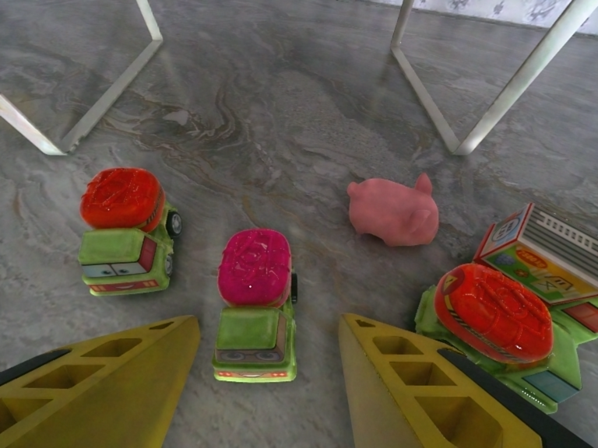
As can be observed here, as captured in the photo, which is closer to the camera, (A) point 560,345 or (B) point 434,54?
(A) point 560,345

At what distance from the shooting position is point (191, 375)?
3.30 inches

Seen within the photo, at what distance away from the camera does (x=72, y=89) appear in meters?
0.193

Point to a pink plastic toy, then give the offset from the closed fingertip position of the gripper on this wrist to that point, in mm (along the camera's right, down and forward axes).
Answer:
(398,218), offset (59, -44, 12)

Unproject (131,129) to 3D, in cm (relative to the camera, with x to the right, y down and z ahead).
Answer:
(-12.9, -7.3, 16.5)

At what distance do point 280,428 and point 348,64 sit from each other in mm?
307

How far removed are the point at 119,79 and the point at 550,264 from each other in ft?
1.053

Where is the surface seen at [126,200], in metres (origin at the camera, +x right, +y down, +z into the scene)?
(-0.067, -0.009, 0.083)

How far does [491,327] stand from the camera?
63 millimetres

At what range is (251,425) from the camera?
77 mm

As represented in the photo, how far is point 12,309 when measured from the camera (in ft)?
0.309

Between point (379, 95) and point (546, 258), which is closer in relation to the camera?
point (546, 258)

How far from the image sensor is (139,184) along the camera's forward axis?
0.089m

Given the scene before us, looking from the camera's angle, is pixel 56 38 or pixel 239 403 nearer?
pixel 239 403

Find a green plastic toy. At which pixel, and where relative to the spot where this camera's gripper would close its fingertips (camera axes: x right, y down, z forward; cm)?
[255, 323], offset (-0.1, -1.1, -2.1)

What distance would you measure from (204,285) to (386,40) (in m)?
0.365

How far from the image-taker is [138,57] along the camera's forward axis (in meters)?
0.225

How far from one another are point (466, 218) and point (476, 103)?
0.150 meters

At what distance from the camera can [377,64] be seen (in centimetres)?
24.3
